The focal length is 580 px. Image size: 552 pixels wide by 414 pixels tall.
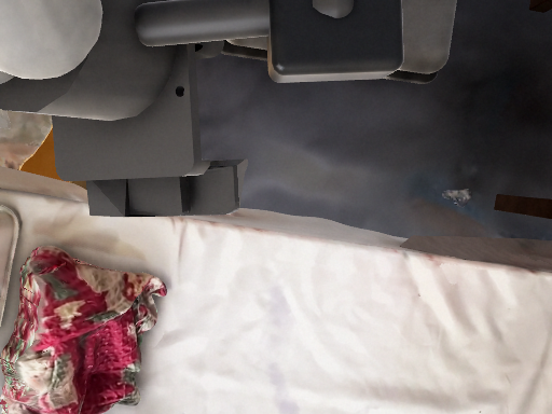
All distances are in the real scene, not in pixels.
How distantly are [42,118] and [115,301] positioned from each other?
448mm

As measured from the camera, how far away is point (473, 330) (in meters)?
0.591

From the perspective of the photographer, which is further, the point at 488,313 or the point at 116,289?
the point at 488,313

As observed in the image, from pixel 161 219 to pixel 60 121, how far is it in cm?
32.7

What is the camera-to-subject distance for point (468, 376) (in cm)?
59.4

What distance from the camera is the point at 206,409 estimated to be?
0.573 meters

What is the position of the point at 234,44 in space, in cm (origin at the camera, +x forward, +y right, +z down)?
(118.3, -8.5, -33.1)

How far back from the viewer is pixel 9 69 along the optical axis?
0.538 feet

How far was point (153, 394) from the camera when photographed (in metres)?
0.567

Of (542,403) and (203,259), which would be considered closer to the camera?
(203,259)

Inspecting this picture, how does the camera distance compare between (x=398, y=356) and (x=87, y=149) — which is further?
(x=398, y=356)

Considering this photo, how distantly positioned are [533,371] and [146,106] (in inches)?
21.11

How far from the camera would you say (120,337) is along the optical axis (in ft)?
1.740

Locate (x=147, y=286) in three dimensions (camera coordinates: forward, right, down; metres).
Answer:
(0.542, -0.120, 0.074)

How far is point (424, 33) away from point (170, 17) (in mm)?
1063

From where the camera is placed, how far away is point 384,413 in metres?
0.589

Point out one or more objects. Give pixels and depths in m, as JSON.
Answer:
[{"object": "red floral cloth", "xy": [81, 334], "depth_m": 0.506}]

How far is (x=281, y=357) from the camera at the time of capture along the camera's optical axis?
0.577 m
